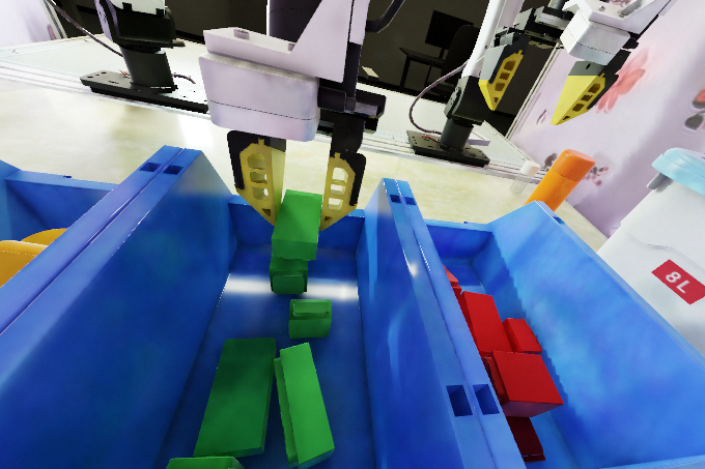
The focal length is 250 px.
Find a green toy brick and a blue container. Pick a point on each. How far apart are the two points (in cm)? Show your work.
Green toy brick: at (292, 244), depth ≈ 18.5 cm
Blue container: at (666, 398), depth ≈ 14.4 cm
Offset across the image ≈ 24.4 cm
Depth offset = 18.5 - 14.4 = 4.1 cm
Total distance = sqrt(offset across the image^2 + depth offset^2) = sqrt(24.4^2 + 4.1^2) = 24.7 cm
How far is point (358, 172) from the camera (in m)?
0.176
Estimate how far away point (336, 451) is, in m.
0.161
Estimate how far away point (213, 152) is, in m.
0.386
